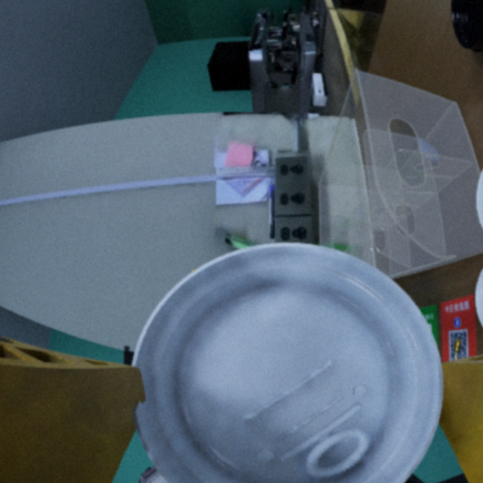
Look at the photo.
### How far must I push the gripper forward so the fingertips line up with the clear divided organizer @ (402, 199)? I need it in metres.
0.170

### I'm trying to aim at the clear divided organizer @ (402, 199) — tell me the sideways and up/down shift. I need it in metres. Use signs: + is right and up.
[0.112, 0.075]

